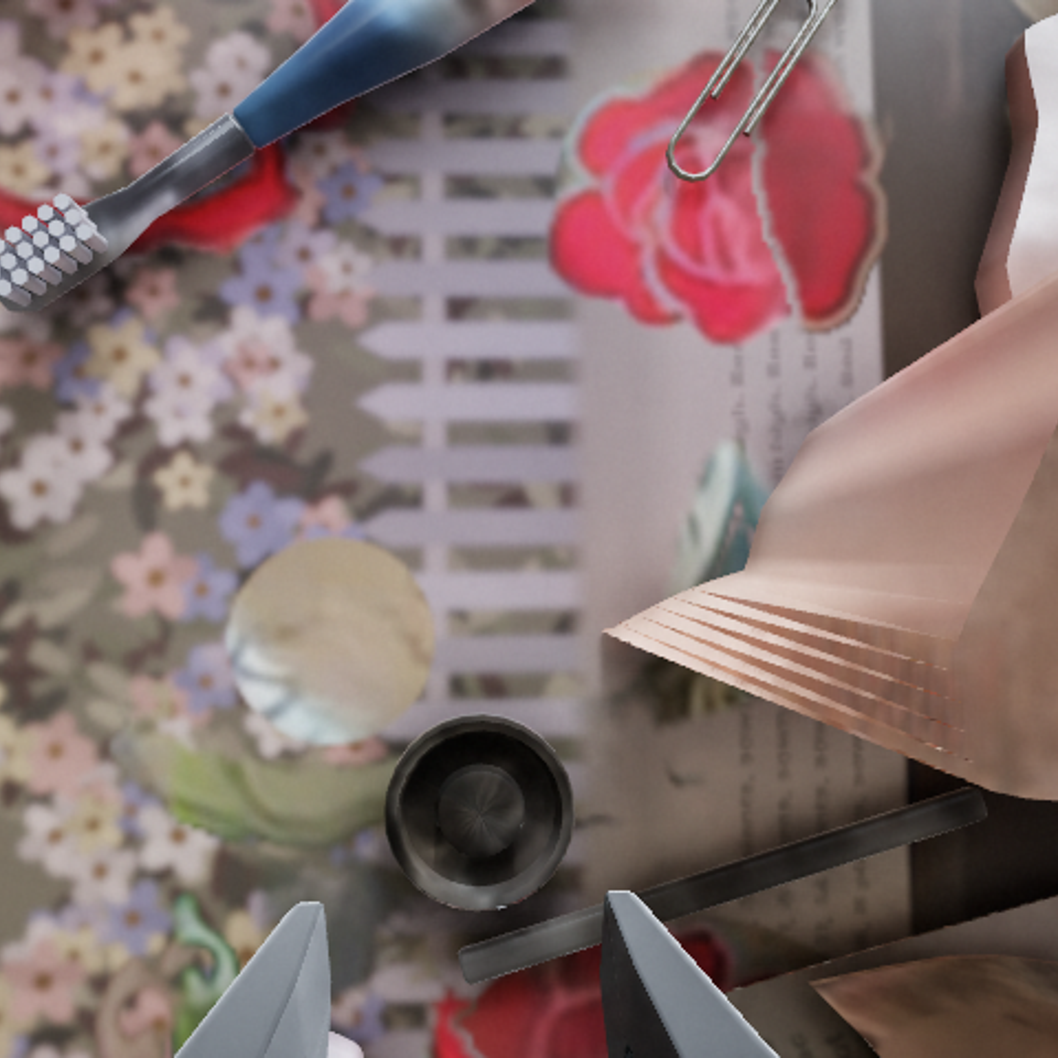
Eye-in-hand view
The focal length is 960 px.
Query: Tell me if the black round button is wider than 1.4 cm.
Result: Yes
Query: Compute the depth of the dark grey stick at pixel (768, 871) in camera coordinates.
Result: 13.7 cm
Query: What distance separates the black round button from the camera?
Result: 13.2 cm
